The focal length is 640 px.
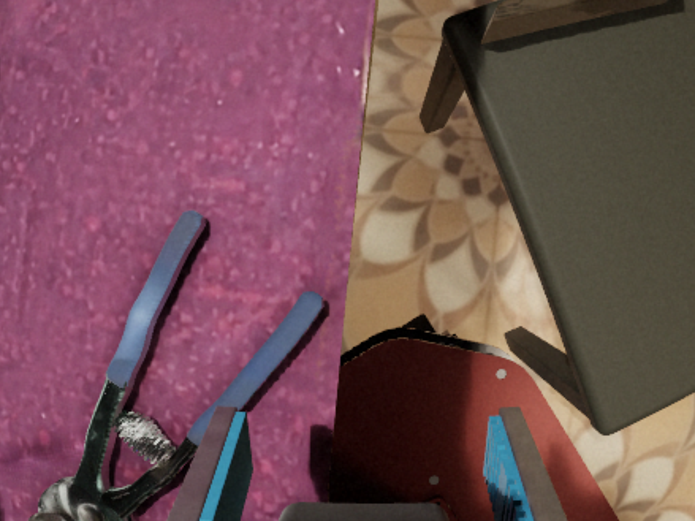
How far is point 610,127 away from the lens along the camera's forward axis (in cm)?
56.5

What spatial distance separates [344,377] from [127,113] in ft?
1.81

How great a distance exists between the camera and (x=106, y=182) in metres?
0.26

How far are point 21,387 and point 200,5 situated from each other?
0.19 meters

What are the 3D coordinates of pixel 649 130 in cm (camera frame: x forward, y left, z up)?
(56.3, -29.2, 12.1)

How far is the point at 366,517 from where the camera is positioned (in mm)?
82

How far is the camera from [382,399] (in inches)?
29.93

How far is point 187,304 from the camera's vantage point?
10.07 inches

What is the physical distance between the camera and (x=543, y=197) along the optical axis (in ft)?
1.87

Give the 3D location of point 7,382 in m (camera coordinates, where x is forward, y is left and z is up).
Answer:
(0.262, 0.154, -0.058)

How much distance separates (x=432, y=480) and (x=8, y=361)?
0.60 metres

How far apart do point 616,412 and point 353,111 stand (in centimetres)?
46.3

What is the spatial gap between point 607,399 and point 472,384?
0.20 meters

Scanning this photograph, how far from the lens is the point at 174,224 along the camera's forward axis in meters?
0.26

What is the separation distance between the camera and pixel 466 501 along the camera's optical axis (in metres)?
0.76

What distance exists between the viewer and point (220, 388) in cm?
25.6

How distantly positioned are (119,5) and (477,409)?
634mm

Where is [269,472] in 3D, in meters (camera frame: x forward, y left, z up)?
(0.257, 0.032, -0.088)
